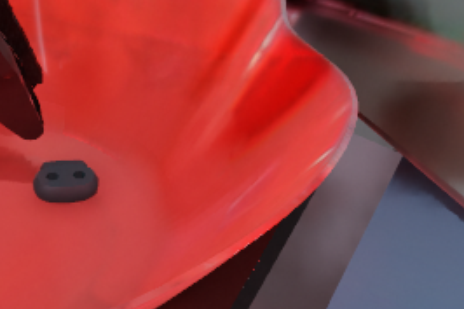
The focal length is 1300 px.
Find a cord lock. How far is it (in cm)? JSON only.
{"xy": [70, 189], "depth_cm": 43.9}
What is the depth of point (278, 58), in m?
0.420
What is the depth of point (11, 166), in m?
0.456
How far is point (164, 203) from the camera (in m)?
0.443
